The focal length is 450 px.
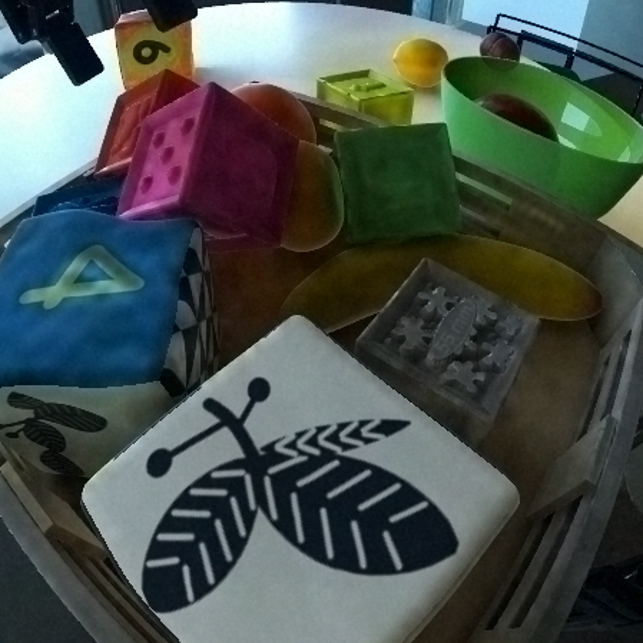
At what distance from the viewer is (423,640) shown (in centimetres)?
13.3

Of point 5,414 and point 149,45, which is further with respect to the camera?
point 149,45

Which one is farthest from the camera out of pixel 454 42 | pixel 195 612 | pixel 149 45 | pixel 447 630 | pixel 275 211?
pixel 454 42

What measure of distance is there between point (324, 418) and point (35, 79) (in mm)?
675

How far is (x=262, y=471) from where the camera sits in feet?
0.307

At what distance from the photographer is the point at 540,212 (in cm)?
22.9

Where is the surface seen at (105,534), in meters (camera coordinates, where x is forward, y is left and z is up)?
(0.085, 0.048, -0.048)

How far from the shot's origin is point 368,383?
0.356 feet

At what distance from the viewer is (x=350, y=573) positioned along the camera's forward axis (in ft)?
0.260

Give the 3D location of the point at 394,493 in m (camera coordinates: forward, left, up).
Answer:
(0.091, -0.016, -0.036)

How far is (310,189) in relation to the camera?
207 mm

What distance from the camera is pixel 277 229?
189mm

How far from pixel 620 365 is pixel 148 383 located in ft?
0.647

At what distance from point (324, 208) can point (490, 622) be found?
19.1cm

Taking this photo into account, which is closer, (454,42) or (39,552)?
(39,552)

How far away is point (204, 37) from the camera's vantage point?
55.6 centimetres

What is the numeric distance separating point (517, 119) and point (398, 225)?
123 mm
